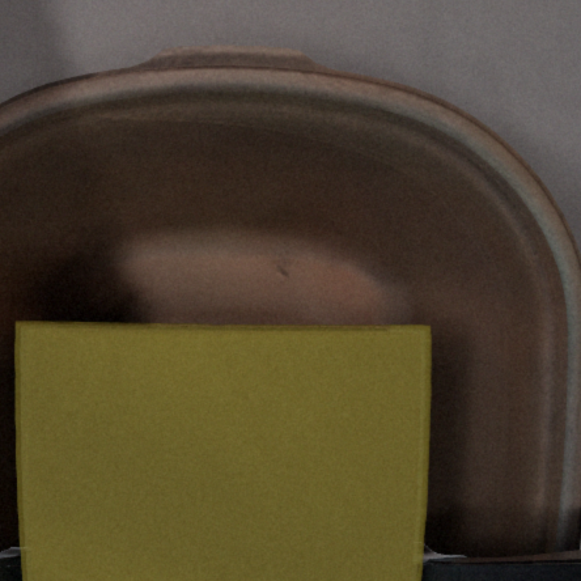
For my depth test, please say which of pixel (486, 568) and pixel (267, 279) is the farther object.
pixel (267, 279)
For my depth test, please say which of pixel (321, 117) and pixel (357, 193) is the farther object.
pixel (357, 193)
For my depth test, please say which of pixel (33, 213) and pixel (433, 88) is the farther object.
pixel (433, 88)
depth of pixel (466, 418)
4.6 inches
